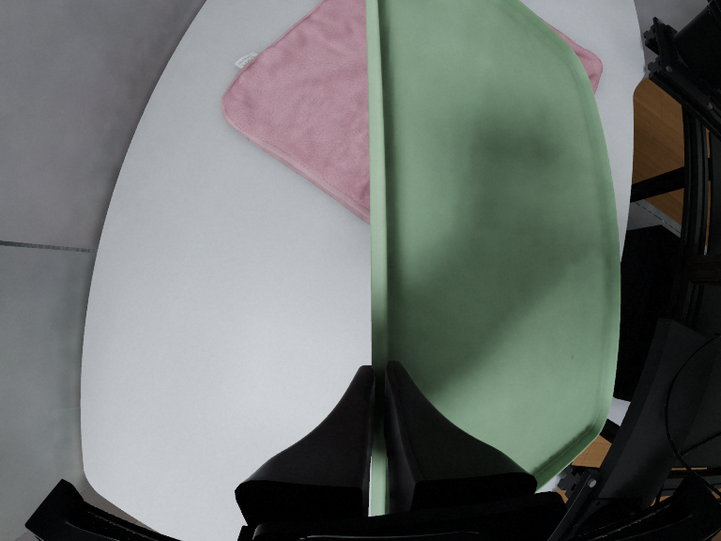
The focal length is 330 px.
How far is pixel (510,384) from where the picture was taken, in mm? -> about 164 mm
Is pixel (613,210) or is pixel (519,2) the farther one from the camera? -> pixel (613,210)
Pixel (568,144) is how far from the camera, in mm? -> about 217 mm
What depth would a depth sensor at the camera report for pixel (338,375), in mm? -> about 305 mm
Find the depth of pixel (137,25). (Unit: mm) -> about 244 mm
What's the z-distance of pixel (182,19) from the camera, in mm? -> about 307 mm
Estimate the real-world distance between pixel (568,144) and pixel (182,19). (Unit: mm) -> about 472 mm
